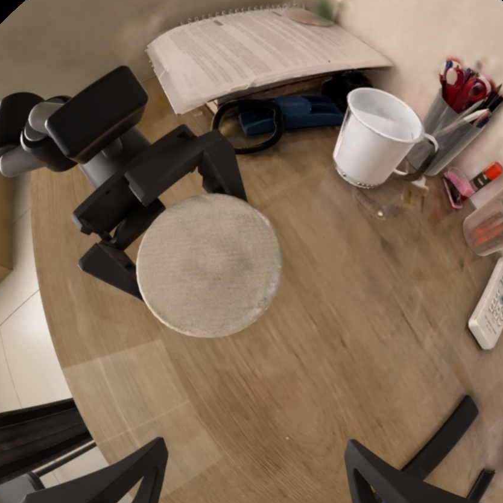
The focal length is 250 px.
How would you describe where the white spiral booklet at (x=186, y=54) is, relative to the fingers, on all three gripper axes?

Left: 3.8 inches, up: 13.6 inches and forward: 7.6 inches.

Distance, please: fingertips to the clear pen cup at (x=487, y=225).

13.3 inches.

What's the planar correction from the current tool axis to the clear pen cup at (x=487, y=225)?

Right: 11.0 inches and up: 4.8 inches.

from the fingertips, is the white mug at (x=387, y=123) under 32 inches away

Yes.

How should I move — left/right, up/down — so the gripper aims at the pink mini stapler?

Right: 10.6 inches and up: 6.9 inches.

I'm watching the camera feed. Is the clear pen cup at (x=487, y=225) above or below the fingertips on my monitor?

Above.

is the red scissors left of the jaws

No.

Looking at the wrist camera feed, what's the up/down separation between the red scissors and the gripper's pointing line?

Up: 10.8 inches.

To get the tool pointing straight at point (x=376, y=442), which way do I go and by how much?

Right: 4.9 inches and down: 4.3 inches.

